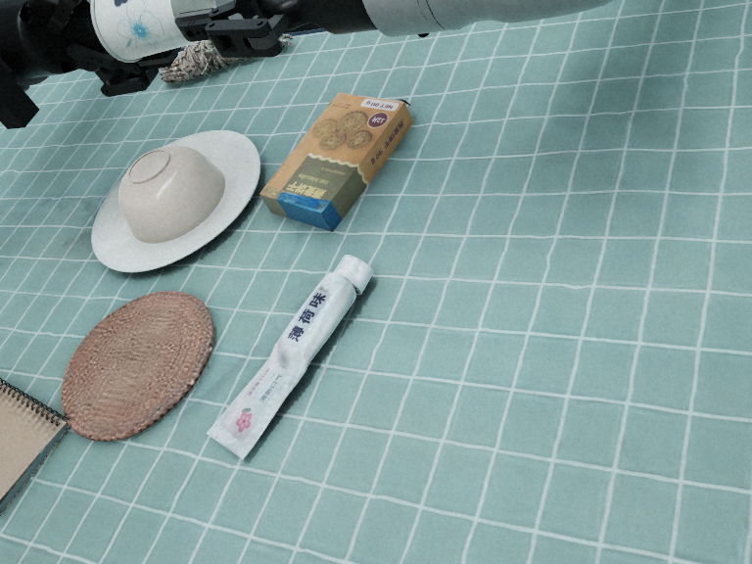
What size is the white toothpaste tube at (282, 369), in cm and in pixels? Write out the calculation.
Physical span ≈ 16.3 cm
Edge pixels: (225, 446), (349, 280)
Apparent span = √((349 − 225)² + (446 − 280)²) = 207 px
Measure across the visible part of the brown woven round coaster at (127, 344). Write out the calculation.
Physical span ≈ 15.6 cm
Edge pixels: (72, 429), (201, 300)
Apparent span = √((201 − 72)² + (429 − 300)²) = 182 px
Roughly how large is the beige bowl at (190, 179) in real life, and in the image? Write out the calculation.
Physical span ≈ 10.9 cm
Edge pixels: (130, 230), (204, 155)
Apparent span = √((204 − 130)² + (230 − 155)²) = 105 px
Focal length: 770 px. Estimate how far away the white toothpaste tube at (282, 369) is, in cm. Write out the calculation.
Depth = focal length × physical span / apparent span = 770 × 16.3 / 207 = 60.6 cm
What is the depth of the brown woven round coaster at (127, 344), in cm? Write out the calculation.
Depth = focal length × physical span / apparent span = 770 × 15.6 / 182 = 66.0 cm
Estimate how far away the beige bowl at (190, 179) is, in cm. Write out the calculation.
Depth = focal length × physical span / apparent span = 770 × 10.9 / 105 = 79.9 cm
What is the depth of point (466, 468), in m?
0.514
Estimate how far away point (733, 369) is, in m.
0.491
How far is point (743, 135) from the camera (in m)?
0.609
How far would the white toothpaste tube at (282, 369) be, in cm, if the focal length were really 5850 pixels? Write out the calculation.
Depth = focal length × physical span / apparent span = 5850 × 16.3 / 207 = 460.7 cm
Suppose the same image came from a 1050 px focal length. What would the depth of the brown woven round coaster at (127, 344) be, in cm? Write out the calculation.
Depth = focal length × physical span / apparent span = 1050 × 15.6 / 182 = 90.0 cm
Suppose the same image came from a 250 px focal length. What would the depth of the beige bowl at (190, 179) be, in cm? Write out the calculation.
Depth = focal length × physical span / apparent span = 250 × 10.9 / 105 = 26.0 cm
